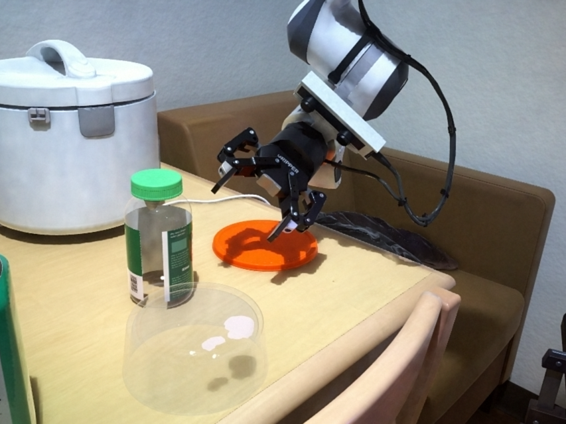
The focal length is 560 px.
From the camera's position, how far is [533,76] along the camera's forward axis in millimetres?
1369

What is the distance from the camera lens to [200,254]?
2.690 ft

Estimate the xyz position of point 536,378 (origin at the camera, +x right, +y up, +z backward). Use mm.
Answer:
(709, -467, -1570)

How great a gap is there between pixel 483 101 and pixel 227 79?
0.70 meters

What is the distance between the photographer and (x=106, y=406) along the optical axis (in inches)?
20.81

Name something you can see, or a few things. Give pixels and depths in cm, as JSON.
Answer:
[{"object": "clear bowl", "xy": [208, 366], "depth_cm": 50.8}, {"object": "wooden chair", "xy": [409, 364], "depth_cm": 45.0}, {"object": "white rice cooker", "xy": [49, 162], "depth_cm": 76.4}]

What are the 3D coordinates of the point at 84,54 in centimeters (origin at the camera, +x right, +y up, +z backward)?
(-44.4, 35.3, -125.8)

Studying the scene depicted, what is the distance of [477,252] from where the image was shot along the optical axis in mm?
1512

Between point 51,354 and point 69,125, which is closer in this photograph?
point 51,354

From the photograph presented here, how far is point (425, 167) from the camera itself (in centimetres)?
155.0

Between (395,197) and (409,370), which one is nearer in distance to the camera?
(409,370)

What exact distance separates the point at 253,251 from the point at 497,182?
866mm

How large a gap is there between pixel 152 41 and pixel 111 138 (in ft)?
2.21

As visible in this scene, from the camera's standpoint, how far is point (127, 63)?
3.007ft

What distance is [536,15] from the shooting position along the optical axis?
1330mm

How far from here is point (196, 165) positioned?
4.219 ft

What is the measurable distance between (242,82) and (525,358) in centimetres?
112.8

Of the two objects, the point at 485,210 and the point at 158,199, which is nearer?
the point at 158,199
